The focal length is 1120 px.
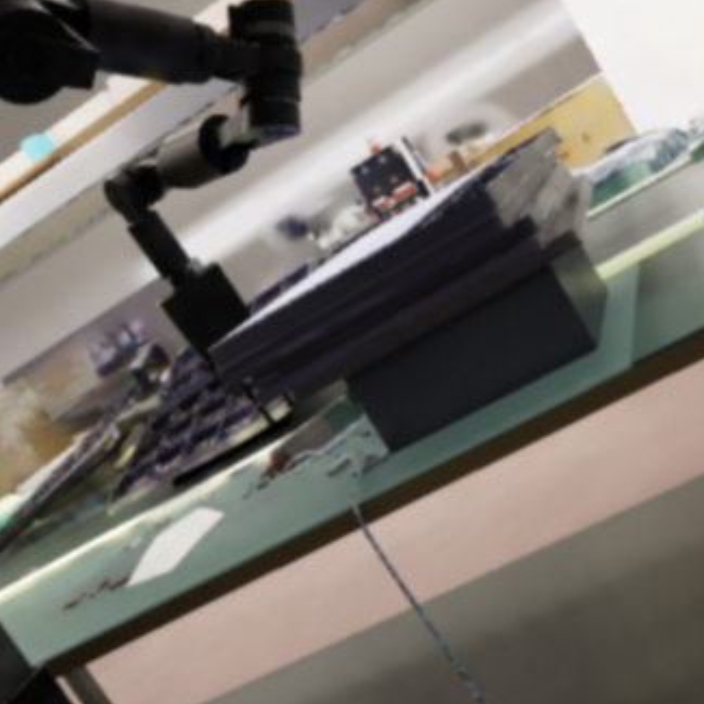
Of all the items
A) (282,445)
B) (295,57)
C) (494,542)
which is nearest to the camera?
(295,57)

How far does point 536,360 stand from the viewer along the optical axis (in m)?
1.155

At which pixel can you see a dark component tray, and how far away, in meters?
[187,393], 2.039 meters

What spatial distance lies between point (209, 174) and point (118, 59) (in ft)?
0.816

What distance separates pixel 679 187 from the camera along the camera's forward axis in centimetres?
178.4

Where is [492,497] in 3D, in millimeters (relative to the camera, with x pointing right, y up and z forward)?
(437, -451, 3445)

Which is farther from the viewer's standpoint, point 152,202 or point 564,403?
point 152,202

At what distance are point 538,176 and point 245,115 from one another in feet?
1.146

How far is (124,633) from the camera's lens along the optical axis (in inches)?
49.50

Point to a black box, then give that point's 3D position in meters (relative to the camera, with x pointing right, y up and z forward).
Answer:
[436,367], at (0.090, -0.016, 1.186)

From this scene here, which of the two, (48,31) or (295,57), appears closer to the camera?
(48,31)

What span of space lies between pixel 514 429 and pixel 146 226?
64.8cm

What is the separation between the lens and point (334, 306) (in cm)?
114.0

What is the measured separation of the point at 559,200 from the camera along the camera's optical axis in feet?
4.336

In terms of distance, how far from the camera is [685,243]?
1.363 m

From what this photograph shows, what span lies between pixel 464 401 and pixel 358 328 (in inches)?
5.47

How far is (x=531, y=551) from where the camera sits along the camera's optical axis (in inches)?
112.60

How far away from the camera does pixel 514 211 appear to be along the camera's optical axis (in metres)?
1.133

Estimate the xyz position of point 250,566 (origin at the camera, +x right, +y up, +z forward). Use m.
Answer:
(-0.108, -0.227, 1.190)
